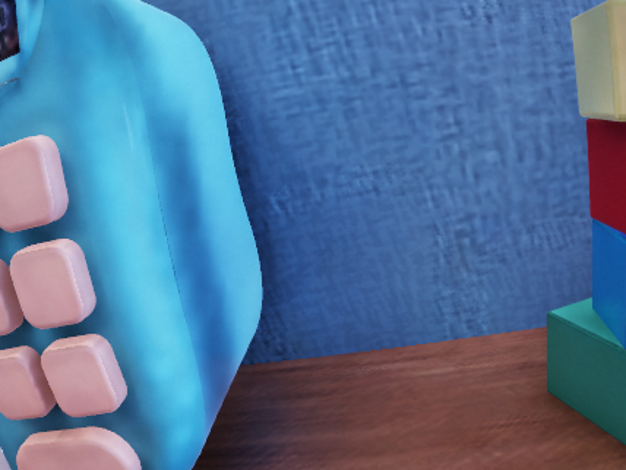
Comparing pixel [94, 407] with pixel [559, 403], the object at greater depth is pixel [559, 403].
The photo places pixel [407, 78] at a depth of 18.9cm.
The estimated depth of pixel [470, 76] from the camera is 18.6cm.
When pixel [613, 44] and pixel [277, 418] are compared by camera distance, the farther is pixel [277, 418].
